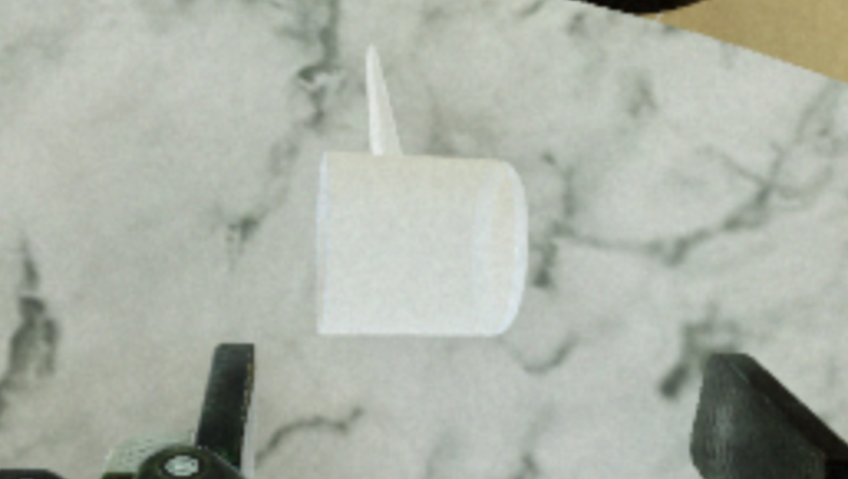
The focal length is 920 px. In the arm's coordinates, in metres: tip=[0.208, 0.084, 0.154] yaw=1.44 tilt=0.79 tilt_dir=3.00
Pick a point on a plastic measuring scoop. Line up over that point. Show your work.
Plastic measuring scoop: pixel (440, 262)
Spot straight below the gripper: (411, 461)
Offset right in the image ≈ 0.002 m
Offset up in the image ≈ 0.038 m
Image right, in the arm's axes = (cos(yaw), sin(yaw)) = (cos(1.44), sin(1.44)) = (0.130, 0.991)
Image up, in the arm's axes = (-sin(yaw), cos(yaw)) = (-0.991, 0.130)
Move = offset right * image right + offset up * image up = 0.002 * (0.130, 0.991) + 0.038 * (-0.991, 0.130) = (-0.037, 0.007) m
New position = tip + move = (0.208, 0.084) + (-0.037, 0.007) = (0.171, 0.091) m
Length of the move = sqrt((-0.037)^2 + 0.007^2) = 0.038 m
Already lined up (within 0.02 m)? 0.038 >= 0.02, so no
